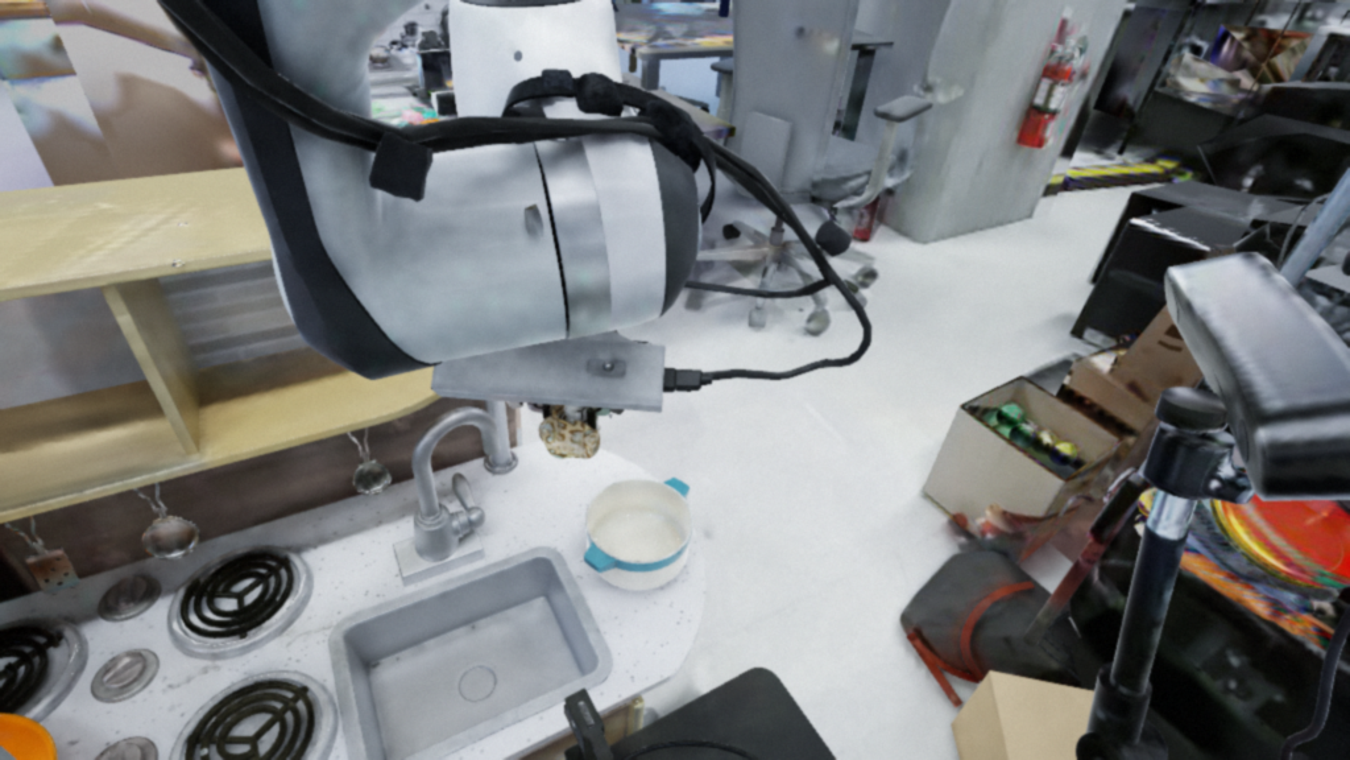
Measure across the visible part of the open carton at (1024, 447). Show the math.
Physical size ~ 38.4 cm
Opposite edges: (968, 534), (1058, 397)
Apparent size = sqrt((1058 - 968)**2 + (534 - 397)**2) = 164 px
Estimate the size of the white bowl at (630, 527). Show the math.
Physical size ~ 13.2 cm
Opposite edges: (638, 479), (638, 589)
Apparent size = 589 - 479 = 110 px
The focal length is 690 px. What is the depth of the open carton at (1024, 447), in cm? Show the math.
Distance = focal length * physical size / apparent size = 690 * 38.4 / 164 = 161.6 cm
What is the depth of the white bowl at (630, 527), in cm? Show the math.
Distance = focal length * physical size / apparent size = 690 * 13.2 / 110 = 82.8 cm
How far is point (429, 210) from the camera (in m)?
0.264
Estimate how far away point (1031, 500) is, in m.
1.460
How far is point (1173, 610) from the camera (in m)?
1.052
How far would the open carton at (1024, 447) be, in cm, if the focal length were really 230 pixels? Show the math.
Distance = focal length * physical size / apparent size = 230 * 38.4 / 164 = 53.9 cm
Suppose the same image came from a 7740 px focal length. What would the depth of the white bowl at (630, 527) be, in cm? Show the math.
Distance = focal length * physical size / apparent size = 7740 * 13.2 / 110 = 928.8 cm
